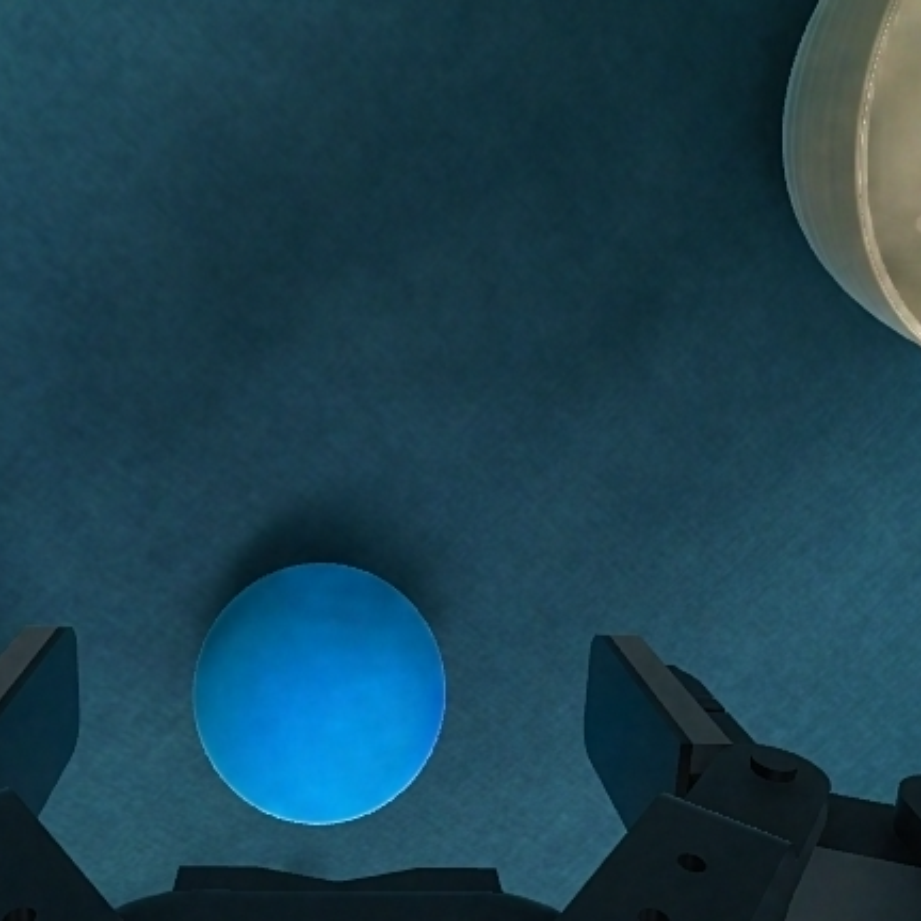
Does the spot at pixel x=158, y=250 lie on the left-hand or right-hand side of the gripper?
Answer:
left
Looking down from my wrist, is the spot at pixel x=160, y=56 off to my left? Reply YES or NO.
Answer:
YES
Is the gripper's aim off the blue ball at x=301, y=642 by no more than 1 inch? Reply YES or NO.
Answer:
YES
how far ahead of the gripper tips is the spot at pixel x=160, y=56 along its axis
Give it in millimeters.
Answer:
66 millimeters
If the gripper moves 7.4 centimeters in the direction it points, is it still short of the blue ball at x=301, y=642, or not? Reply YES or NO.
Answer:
NO
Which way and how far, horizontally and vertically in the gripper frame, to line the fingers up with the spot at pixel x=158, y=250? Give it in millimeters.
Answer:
41 millimeters to the left, 73 millimeters up
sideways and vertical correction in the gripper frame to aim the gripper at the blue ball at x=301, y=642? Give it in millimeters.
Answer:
8 millimeters to the left, 13 millimeters down
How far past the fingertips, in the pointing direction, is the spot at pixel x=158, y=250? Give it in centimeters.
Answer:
7.2 centimeters
